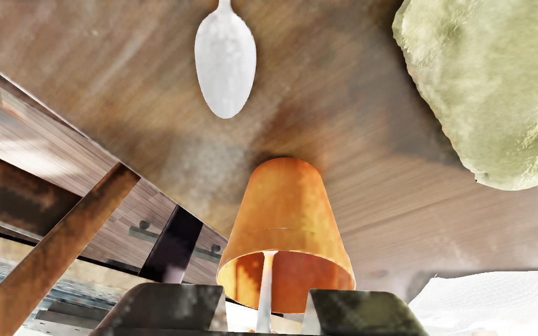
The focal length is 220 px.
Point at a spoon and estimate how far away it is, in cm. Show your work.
Position in the image: (232, 36)
Endpoints: (195, 59), (256, 59)
Size in the image = 256 − 195 = 61 px
Real size ≈ 3.4 cm
Depth = focal length × real size / size in the image = 220 × 3.4 / 61 = 12.3 cm
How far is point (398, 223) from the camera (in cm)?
21.3
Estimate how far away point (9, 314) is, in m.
0.137
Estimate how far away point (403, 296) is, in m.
0.305
